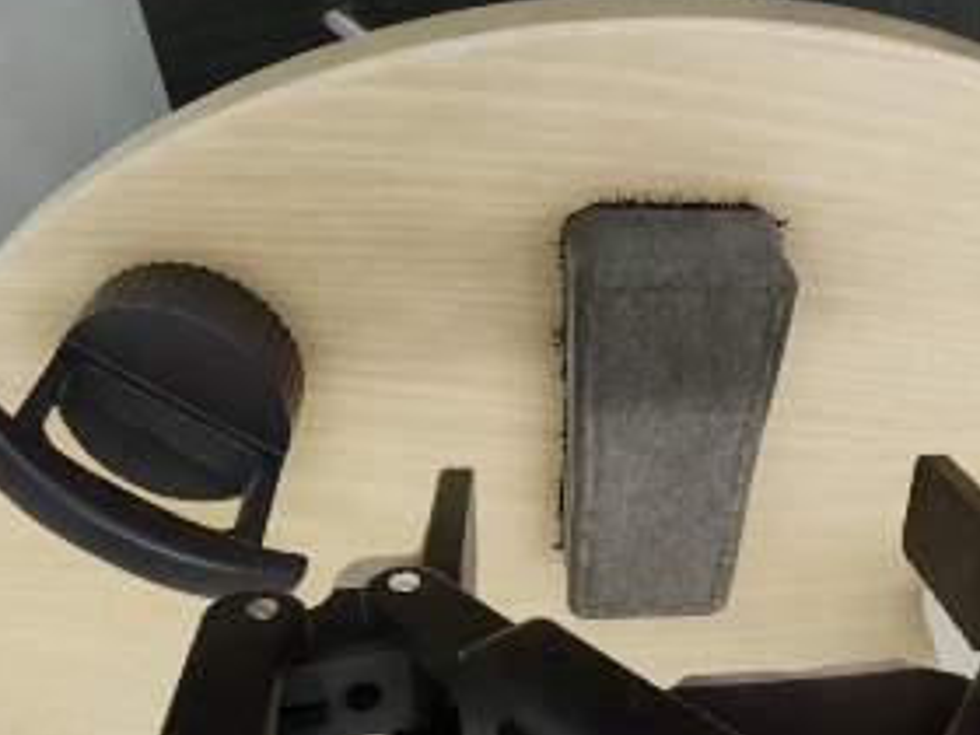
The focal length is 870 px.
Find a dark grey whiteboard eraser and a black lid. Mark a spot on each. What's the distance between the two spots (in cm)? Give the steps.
Dark grey whiteboard eraser: pixel (656, 435), depth ≈ 21.1 cm
Black lid: pixel (222, 393), depth ≈ 20.9 cm
Gap in the image plane ≈ 10.9 cm
Depth gap = 21.1 − 20.9 = 0.2 cm
Straight-line distance = √(gap in the image plane² + depth gap²) = √(10.9² + 0.2²) = 10.9 cm
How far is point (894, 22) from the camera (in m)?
0.190
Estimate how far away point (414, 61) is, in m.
0.178
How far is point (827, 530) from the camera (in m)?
0.279
